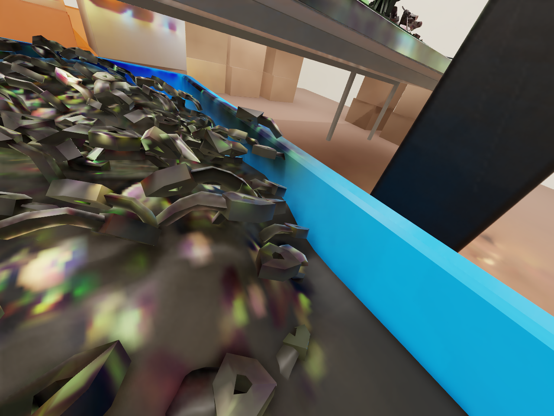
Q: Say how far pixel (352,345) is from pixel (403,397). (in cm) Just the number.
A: 2.6
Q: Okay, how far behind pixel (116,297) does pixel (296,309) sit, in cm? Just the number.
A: 3.6
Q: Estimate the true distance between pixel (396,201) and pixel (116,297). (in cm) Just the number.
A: 43.1
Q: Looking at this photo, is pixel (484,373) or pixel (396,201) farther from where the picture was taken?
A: pixel (396,201)
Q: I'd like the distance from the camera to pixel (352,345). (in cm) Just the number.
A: 9.9
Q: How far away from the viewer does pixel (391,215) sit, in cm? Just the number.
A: 10.7
